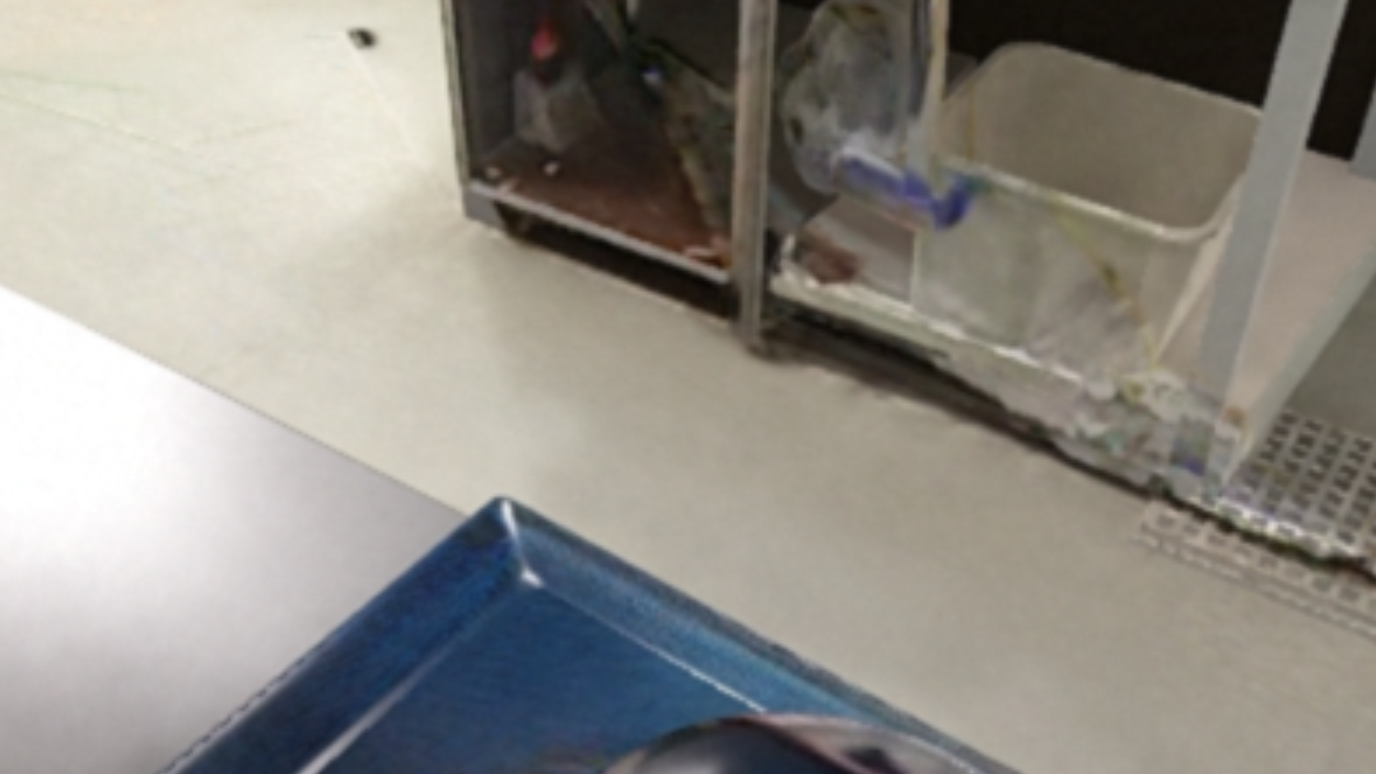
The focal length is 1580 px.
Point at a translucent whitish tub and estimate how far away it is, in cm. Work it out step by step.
Pixel: (1076, 155)
Endpoints: (1030, 353), (1116, 66)
Apparent size = √((1116 - 1030)² + (353 - 66)²) = 300 px
Real size ≈ 33.8 cm
Depth = focal length · real size / apparent size = 1580 · 33.8 / 300 = 178.0 cm
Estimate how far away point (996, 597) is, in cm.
155.0
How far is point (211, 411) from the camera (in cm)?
70.6
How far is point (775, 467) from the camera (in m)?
1.705
